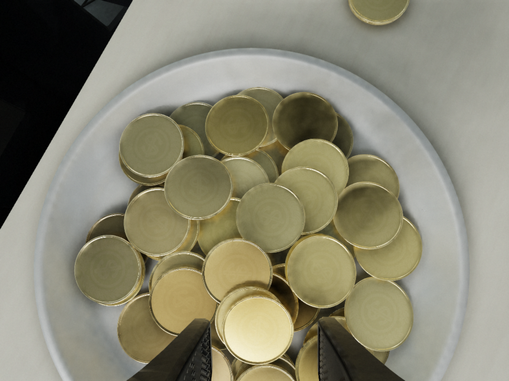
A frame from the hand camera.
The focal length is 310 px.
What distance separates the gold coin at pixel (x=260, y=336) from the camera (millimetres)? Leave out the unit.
145
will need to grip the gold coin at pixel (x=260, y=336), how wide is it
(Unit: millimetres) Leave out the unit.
34
